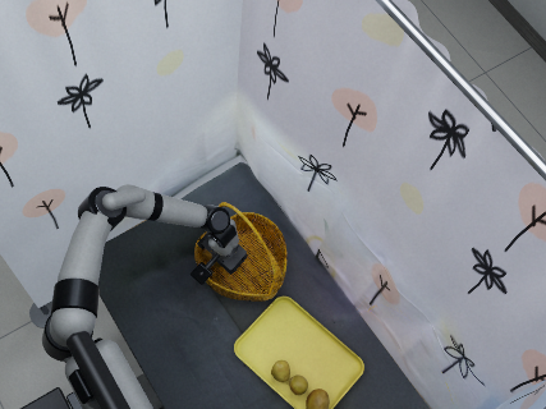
Relative to the camera, the wicker basket at 275,270 sits at a depth of 1.85 meters.
Relative to the camera, the surface at 294,344 sits at a depth of 1.99 meters.
Relative to the camera, the surface at 334,363 sits at a depth of 1.98 meters.
Relative to the camera, the surface at 528,86 sits at a depth of 3.33 meters.
Relative to the camera, the surface at 30,332 sits at a depth of 2.69 meters.
Relative to the camera, the surface at 512,67 sits at a depth of 3.36 meters.
The camera sees the surface at 453,61 at a depth of 3.35 meters.
The surface at 449,21 lies at roughly 3.45 meters from the camera.
